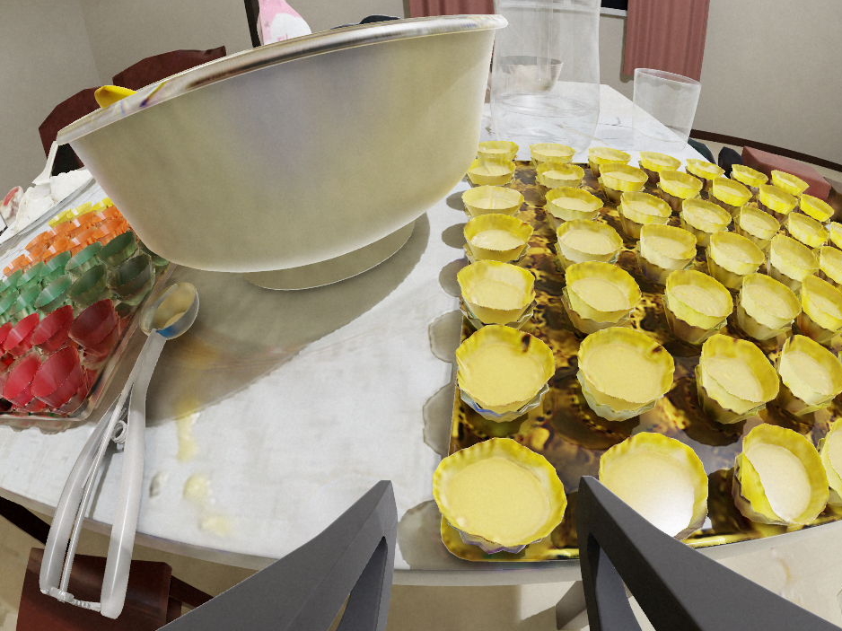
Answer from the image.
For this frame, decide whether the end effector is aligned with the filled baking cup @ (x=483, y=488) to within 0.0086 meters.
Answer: no
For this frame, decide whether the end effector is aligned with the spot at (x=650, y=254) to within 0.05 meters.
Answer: no
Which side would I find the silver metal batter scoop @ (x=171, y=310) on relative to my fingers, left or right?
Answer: Should be left.
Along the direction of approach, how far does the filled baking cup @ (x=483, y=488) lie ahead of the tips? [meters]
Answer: Still 0.026 meters.
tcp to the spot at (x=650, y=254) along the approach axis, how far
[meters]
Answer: Close to 0.155 meters.
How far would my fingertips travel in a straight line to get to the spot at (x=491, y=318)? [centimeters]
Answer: 10.8 centimeters from the fingertips.
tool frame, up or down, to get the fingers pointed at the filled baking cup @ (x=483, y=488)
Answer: The gripper should go down.
